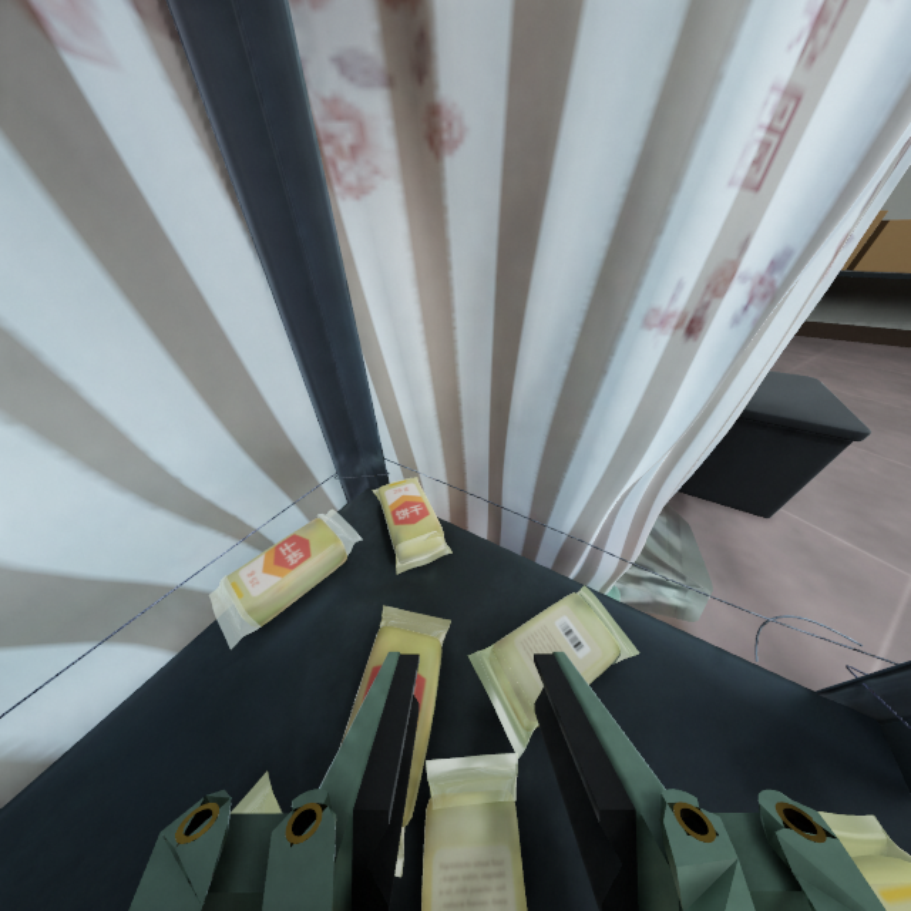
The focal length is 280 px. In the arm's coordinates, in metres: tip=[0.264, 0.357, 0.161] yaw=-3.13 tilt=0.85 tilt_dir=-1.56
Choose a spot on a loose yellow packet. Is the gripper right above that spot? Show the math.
Loose yellow packet: pixel (406, 537)
Spot straight below the gripper: (471, 712)
Gap right in the image ≈ -0.043 m
Gap up in the image ≈ 0.091 m
Image right, in the arm's axes = (cos(yaw), sin(yaw)) = (cos(-3.13), sin(-3.13)) = (-1.000, -0.012)
Image up, in the arm's axes = (-sin(yaw), cos(yaw)) = (0.012, -1.000)
Move = gap right × image right + gap up × image up = -0.043 × (-1.000, -0.012) + 0.091 × (0.012, -1.000) = (0.044, -0.090) m
Goal = tip + move = (0.264, 0.357) + (0.044, -0.090) = (0.308, 0.267) m
Length of the move = √(0.044² + (-0.090)²) = 0.100 m
Lined up (within 0.02 m)? 0.100 ≥ 0.02, so no
